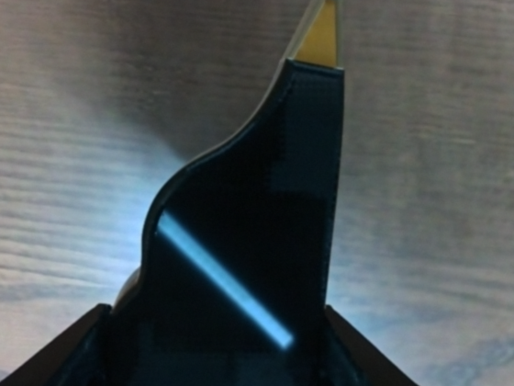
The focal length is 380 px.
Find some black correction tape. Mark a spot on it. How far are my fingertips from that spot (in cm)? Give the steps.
Where the fingertips would meet: pixel (211, 325), depth ≈ 9.4 cm
Black correction tape: pixel (234, 269), depth ≈ 7.5 cm
Forward = object depth − fingertip depth = 7.5 − 9.4 = -1.9 cm
Right of the fingertips ≈ 0.5 cm
Down from the fingertips ≈ -1.8 cm
Total distance = √(forward² + right² + down²) = √((-1.9)² + 0.5² + (-1.8)²) = 2.7 cm
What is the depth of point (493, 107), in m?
0.153
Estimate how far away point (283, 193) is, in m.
0.071
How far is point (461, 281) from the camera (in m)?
0.172
